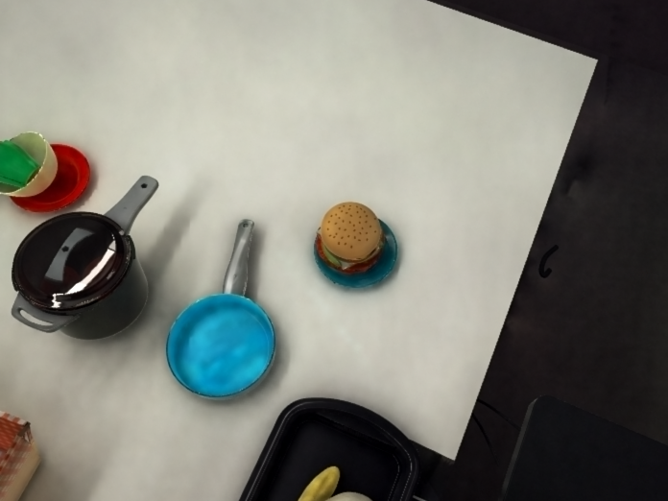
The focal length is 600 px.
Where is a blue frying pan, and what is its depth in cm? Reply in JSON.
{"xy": [213, 331], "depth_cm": 66.4}
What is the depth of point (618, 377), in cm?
145.8
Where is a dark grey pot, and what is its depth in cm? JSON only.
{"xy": [107, 314], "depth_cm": 60.3}
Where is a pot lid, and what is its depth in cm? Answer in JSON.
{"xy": [51, 268], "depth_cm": 57.6}
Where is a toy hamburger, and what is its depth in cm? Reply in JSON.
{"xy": [360, 236], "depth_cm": 65.1}
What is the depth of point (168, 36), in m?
0.84
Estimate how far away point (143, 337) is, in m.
0.66
